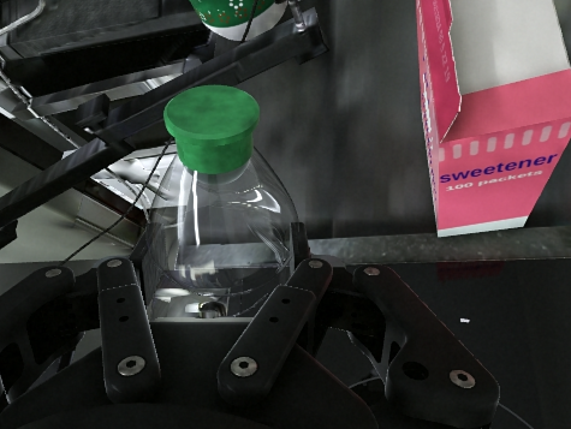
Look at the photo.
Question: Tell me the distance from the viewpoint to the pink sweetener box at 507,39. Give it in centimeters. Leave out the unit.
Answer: 21.8

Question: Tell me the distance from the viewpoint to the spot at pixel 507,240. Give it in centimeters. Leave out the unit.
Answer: 32.3

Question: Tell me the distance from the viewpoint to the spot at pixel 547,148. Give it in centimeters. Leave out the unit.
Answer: 21.6

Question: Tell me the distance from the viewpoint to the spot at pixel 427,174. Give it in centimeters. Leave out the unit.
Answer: 36.4

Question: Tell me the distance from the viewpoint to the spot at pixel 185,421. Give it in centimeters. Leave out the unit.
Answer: 5.5

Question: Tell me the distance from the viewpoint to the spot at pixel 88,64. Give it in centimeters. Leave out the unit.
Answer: 73.1

